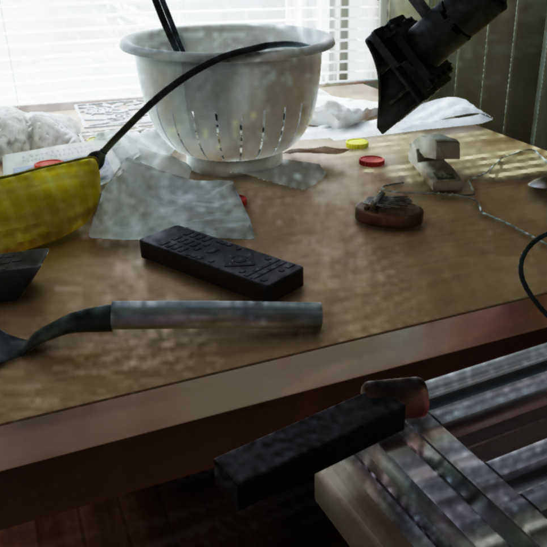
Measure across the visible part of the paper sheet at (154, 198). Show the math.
Actual size ≈ 15.1 cm
Opposite edges: (100, 198), (240, 198)
Size in pixels = 240 − 100 = 140 px
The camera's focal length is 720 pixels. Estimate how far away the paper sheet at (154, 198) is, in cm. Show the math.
Depth = focal length × actual size ÷ size in pixels = 720 × 15.1 ÷ 140 = 77.7 cm
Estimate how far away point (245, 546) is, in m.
1.31
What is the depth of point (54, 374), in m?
0.50
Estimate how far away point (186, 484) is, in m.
1.46
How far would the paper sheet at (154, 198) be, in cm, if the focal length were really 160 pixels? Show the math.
Depth = focal length × actual size ÷ size in pixels = 160 × 15.1 ÷ 140 = 17.3 cm
